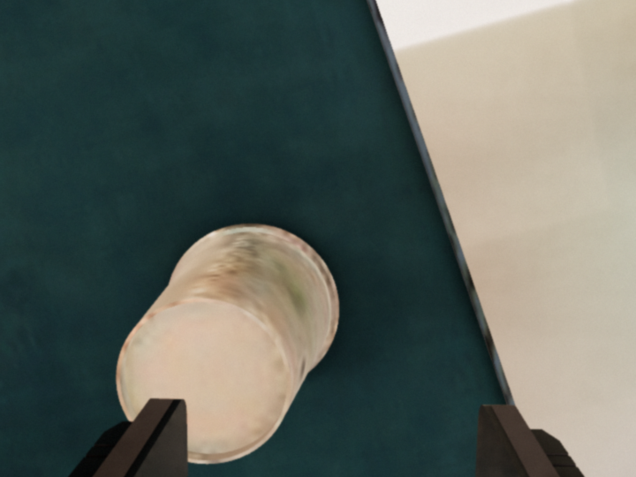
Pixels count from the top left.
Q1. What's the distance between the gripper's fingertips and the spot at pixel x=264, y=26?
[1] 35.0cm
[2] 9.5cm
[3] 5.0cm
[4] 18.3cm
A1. 4

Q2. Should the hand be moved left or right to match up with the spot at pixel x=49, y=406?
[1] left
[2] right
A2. 1

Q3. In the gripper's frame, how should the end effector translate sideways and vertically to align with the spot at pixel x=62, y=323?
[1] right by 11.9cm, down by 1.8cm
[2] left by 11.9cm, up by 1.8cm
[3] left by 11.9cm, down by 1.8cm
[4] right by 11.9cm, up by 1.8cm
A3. 3

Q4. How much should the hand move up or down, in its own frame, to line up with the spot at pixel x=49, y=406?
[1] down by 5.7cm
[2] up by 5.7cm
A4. 1

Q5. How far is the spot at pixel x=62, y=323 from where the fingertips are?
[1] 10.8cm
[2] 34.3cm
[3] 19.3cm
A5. 3

